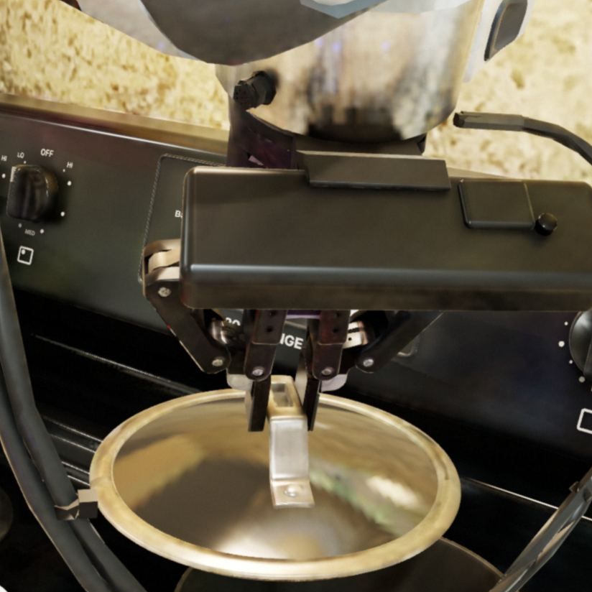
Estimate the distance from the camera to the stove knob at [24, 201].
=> Seen from the camera, the stove knob at [24, 201] lies at a depth of 800 millimetres.
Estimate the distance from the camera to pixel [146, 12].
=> Seen from the camera, pixel [146, 12] lies at a depth of 216 millimetres.
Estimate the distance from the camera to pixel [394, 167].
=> Seen from the camera, pixel [394, 167] lies at a depth of 306 millimetres.
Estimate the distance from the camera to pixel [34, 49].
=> Seen from the camera, pixel [34, 49] lies at a depth of 907 millimetres.
